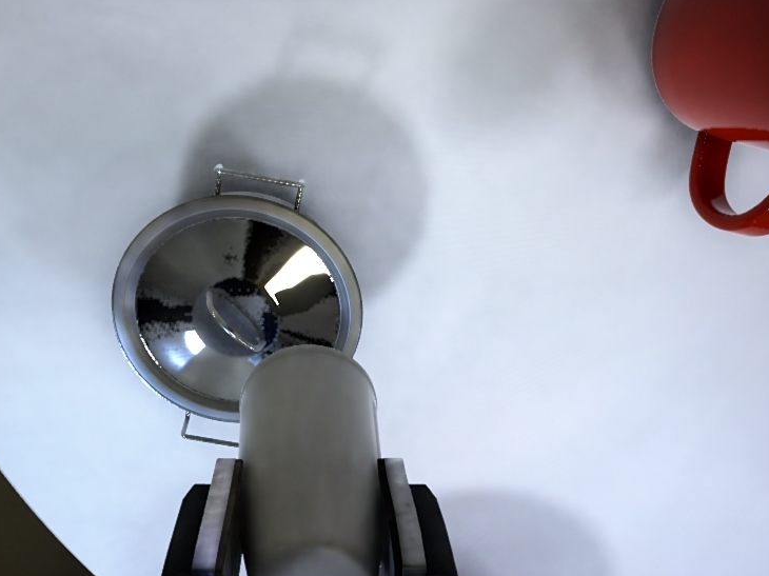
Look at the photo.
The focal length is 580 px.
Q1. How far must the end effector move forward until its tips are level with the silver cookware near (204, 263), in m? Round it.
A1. 0.09 metres

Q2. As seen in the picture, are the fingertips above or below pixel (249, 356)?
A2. below

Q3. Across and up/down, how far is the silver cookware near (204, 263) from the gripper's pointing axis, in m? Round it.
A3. left: 0.04 metres / up: 0.03 metres

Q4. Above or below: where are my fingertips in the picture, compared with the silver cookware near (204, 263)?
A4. below

